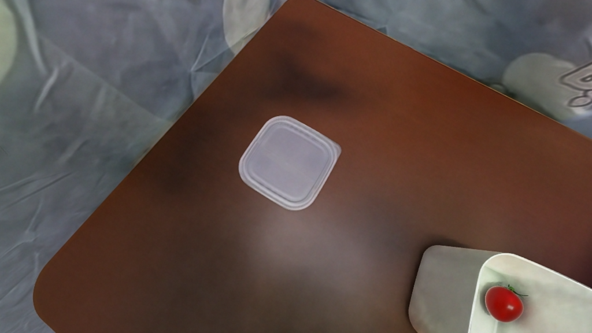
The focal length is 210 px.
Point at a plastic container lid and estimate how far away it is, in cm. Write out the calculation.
Pixel: (276, 164)
Edge pixels: (252, 140), (324, 183)
Size in the image = √((324 − 252)² + (183 − 140)²) = 84 px
Actual size ≈ 11.6 cm
Distance from the camera = focal length × actual size ÷ size in the image = 210 × 11.6 ÷ 84 = 29.0 cm
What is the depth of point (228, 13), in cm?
33.2
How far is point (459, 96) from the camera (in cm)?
32.7
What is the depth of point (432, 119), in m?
0.316
